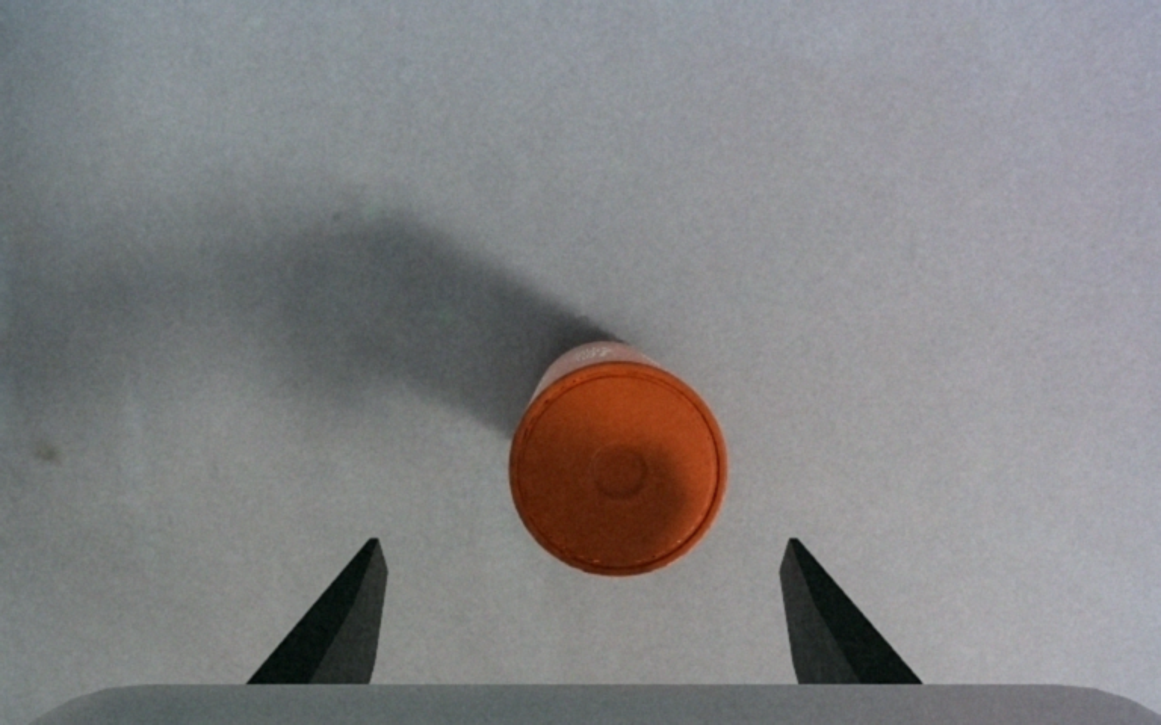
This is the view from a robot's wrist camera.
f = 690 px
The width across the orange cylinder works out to 0.05 m.
